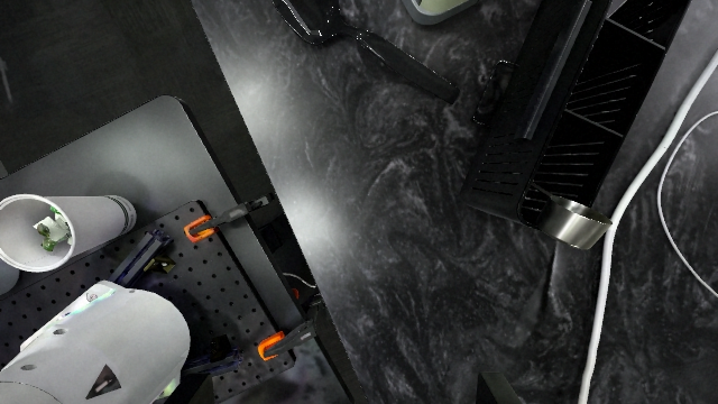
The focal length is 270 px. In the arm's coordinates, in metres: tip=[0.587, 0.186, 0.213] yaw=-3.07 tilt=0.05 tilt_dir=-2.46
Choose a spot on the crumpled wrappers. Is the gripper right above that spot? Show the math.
Crumpled wrappers: pixel (55, 232)
Where the gripper would land: (348, 229)
Gap right in the picture ≈ -0.337 m
Gap up in the picture ≈ 0.001 m
Picture right, in the arm's axes = (cos(yaw), sin(yaw)) = (cos(-3.07), sin(-3.07)) = (-0.997, -0.072)
Picture up, in the arm's axes = (-sin(yaw), cos(yaw)) = (0.072, -0.997)
Move = gap right * picture right + gap up * picture up = -0.337 * (-0.997, -0.072) + 0.001 * (0.072, -0.997) = (0.336, 0.023) m
Target = tip + move = (0.587, 0.186) + (0.336, 0.023) = (0.923, 0.209) m
Distance to move = sqrt(0.336^2 + 0.023^2) = 0.337 m
Lined up (within 0.02 m)? 0.337 >= 0.02, so no
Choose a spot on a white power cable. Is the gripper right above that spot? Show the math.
White power cable: pixel (655, 157)
Where the gripper would land: (348, 229)
Gap right in the picture ≈ 0.371 m
Gap up in the picture ≈ 0.089 m
Picture right, in the arm's axes = (cos(yaw), sin(yaw)) = (cos(-3.07), sin(-3.07)) = (-0.997, -0.072)
Picture up, in the arm's axes = (-sin(yaw), cos(yaw)) = (0.072, -0.997)
Move = gap right * picture right + gap up * picture up = 0.371 * (-0.997, -0.072) + 0.089 * (0.072, -0.997) = (-0.363, -0.115) m
Target = tip + move = (0.587, 0.186) + (-0.363, -0.115) = (0.224, 0.071) m
Distance to move = sqrt((-0.363)^2 + (-0.115)^2) = 0.381 m
Lined up (within 0.02 m)? 0.381 >= 0.02, so no
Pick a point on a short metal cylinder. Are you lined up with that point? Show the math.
Short metal cylinder: pixel (563, 217)
Where the gripper would land: (348, 229)
Gap right in the picture ≈ 0.157 m
Gap up in the picture ≈ 0.040 m
Picture right, in the arm's axes = (cos(yaw), sin(yaw)) = (cos(-3.07), sin(-3.07)) = (-0.997, -0.072)
Picture up, in the arm's axes = (-sin(yaw), cos(yaw)) = (0.072, -0.997)
Move = gap right * picture right + gap up * picture up = 0.157 * (-0.997, -0.072) + 0.040 * (0.072, -0.997) = (-0.154, -0.051) m
Target = tip + move = (0.587, 0.186) + (-0.154, -0.051) = (0.433, 0.135) m
Distance to move = sqrt((-0.154)^2 + (-0.051)^2) = 0.162 m
Lined up (within 0.02 m)? 0.162 >= 0.02, so no
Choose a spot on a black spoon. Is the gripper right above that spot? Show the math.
Black spoon: pixel (323, 26)
Where the gripper would land: (348, 229)
Gap right in the picture ≈ -0.026 m
Gap up in the picture ≈ 0.232 m
Picture right, in the arm's axes = (cos(yaw), sin(yaw)) = (cos(-3.07), sin(-3.07)) = (-0.997, -0.072)
Picture up, in the arm's axes = (-sin(yaw), cos(yaw)) = (0.072, -0.997)
Move = gap right * picture right + gap up * picture up = -0.026 * (-0.997, -0.072) + 0.232 * (0.072, -0.997) = (0.043, -0.229) m
Target = tip + move = (0.587, 0.186) + (0.043, -0.229) = (0.630, -0.043) m
Distance to move = sqrt(0.043^2 + (-0.229)^2) = 0.233 m
Lined up (within 0.02 m)? 0.233 >= 0.02, so no
